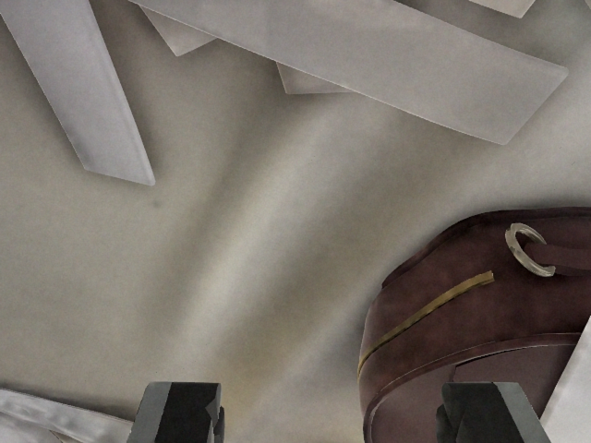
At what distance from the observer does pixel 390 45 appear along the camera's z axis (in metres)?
0.128

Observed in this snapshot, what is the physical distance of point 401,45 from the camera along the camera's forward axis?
0.418ft

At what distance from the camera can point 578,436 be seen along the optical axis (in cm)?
19.9

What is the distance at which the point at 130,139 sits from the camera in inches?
6.93

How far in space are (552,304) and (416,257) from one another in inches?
2.58

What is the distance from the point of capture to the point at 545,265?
0.567 feet

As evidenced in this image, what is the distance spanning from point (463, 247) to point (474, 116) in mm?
77

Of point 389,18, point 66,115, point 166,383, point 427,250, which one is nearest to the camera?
point 166,383

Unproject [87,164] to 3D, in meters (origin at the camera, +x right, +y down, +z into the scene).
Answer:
(-0.089, -0.024, 0.195)

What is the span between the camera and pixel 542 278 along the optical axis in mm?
177

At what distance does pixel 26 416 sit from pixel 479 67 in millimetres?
413

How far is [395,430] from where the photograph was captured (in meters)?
0.234

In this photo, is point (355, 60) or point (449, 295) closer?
point (355, 60)

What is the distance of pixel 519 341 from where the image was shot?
165 mm

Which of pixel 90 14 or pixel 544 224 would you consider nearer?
pixel 90 14

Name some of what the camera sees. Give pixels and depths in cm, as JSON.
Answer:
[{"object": "white strip", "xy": [63, 48], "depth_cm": 14.4}]

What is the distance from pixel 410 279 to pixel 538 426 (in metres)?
0.139

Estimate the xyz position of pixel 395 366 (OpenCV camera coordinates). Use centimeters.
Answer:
(4.5, 6.6, 20.8)
